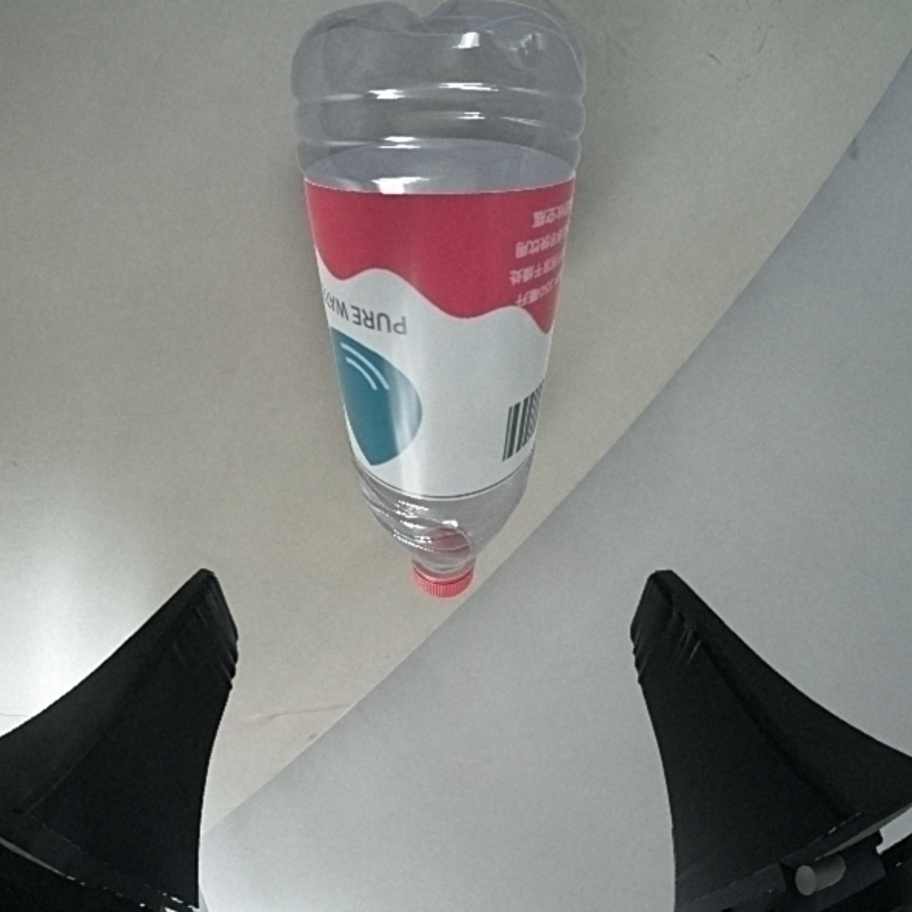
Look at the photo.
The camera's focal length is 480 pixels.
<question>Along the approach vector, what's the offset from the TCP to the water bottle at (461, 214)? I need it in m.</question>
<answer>0.017 m</answer>
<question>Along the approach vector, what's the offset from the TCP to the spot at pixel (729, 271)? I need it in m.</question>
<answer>0.156 m</answer>
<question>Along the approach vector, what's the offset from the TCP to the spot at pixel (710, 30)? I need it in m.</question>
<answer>0.100 m</answer>
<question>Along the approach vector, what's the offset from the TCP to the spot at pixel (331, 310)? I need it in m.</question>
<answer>0.038 m</answer>
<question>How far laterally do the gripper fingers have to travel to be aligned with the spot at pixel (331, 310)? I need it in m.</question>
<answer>Left 0.024 m</answer>
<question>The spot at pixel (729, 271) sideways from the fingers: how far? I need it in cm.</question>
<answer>Right 15.1 cm</answer>
